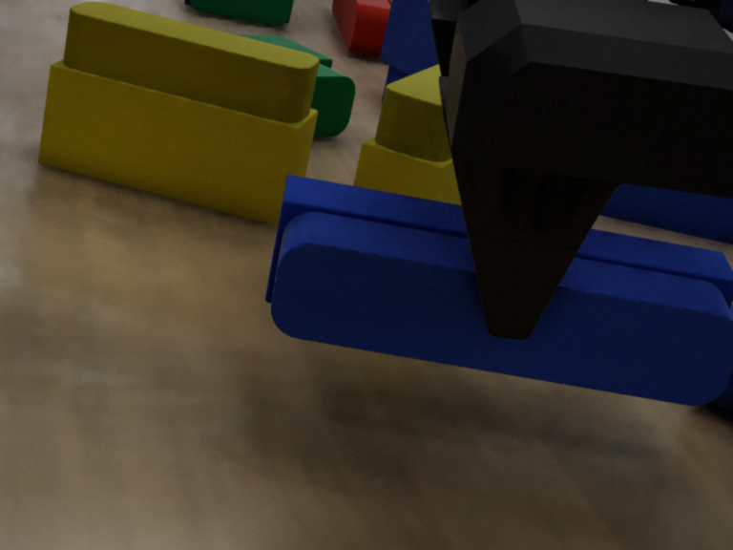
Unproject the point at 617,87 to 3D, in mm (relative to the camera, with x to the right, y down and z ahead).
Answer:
(48, -36, 275)

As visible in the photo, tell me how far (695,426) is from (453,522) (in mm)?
116

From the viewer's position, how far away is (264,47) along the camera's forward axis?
527 mm

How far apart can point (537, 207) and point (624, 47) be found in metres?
0.08

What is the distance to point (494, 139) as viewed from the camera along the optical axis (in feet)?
0.92

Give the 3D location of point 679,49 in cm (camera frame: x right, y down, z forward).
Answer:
(6.0, -4.3, 27.7)

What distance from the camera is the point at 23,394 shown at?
368 millimetres

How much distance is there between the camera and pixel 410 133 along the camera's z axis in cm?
50.6

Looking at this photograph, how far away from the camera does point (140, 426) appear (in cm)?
36.6

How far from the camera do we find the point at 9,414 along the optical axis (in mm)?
357

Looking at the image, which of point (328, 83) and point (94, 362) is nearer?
point (94, 362)

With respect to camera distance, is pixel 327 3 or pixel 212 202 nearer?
pixel 212 202

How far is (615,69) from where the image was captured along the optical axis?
0.899 ft

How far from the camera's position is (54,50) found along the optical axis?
2.280 ft

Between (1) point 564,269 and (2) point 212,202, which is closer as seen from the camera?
(1) point 564,269

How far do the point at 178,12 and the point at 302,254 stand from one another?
0.49 meters

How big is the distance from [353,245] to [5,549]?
0.12 m
